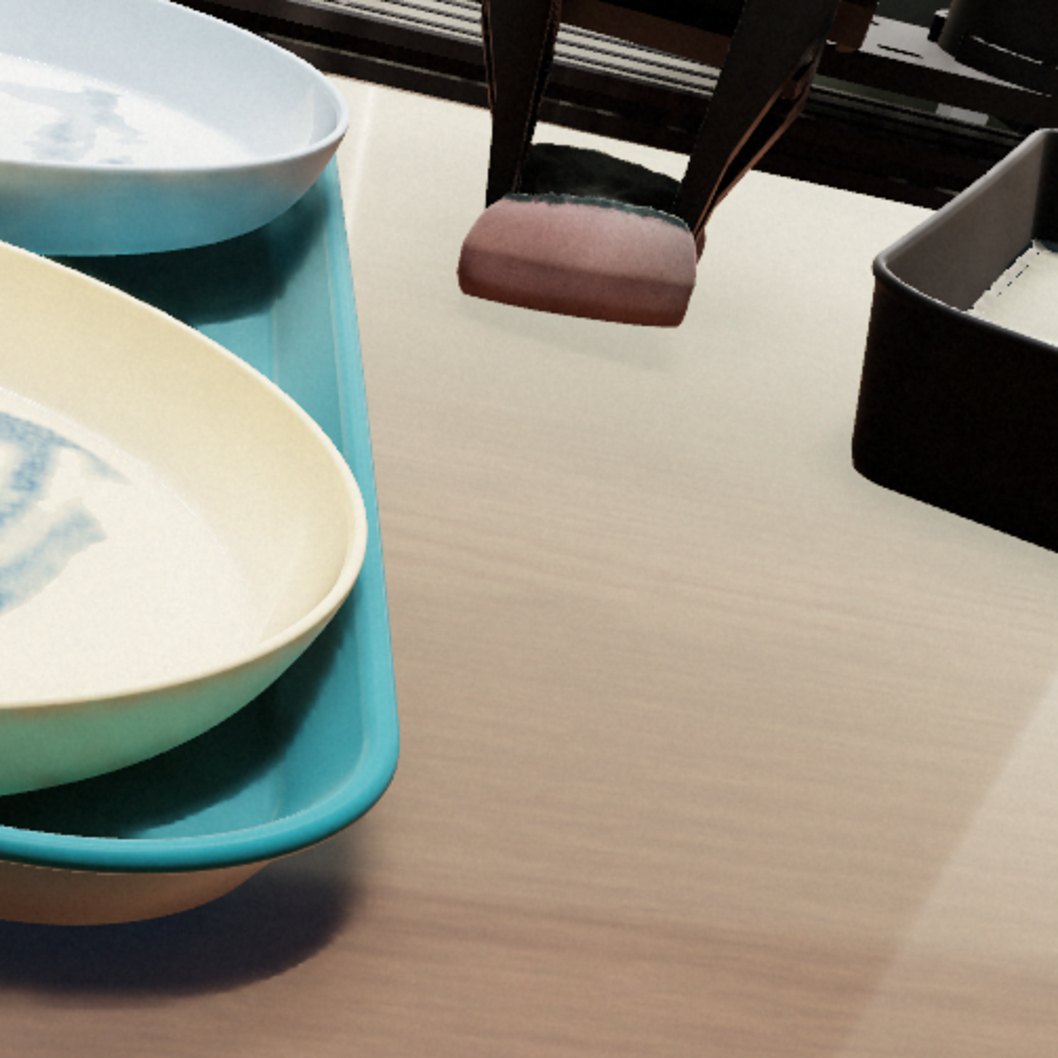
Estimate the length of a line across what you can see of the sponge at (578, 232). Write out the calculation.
Physical span: about 5.0 cm
Edge pixels: (482, 212), (700, 259)
Span in pixels = sqrt((700 - 482)^2 + (259 - 212)^2) = 223 px
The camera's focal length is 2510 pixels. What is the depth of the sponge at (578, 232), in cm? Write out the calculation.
Depth = focal length * physical span / span in pixels = 2510 * 5.0 / 223 = 56.3 cm
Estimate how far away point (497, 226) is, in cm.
56.6
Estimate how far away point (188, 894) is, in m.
0.308
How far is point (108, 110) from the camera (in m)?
0.578
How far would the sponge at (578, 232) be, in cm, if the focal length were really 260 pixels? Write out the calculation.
Depth = focal length * physical span / span in pixels = 260 * 5.0 / 223 = 5.8 cm
